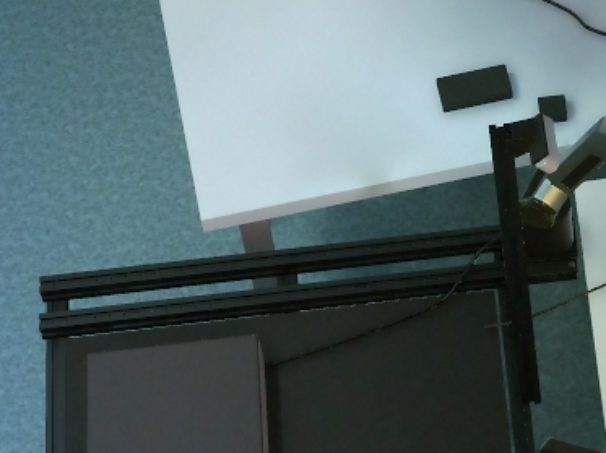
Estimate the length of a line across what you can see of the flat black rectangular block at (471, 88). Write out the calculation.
True size ~ 11.7 cm
Endpoints: (439, 95), (509, 81)
Size in the image = sqrt((509 - 439)**2 + (95 - 81)**2) = 71 px
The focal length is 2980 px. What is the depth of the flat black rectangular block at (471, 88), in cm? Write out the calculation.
Depth = focal length * true size / size in the image = 2980 * 11.7 / 71 = 491.1 cm
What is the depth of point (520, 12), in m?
4.917
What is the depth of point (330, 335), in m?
4.569
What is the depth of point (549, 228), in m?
4.513
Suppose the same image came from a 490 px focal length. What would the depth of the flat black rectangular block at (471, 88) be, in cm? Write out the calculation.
Depth = focal length * true size / size in the image = 490 * 11.7 / 71 = 80.7 cm
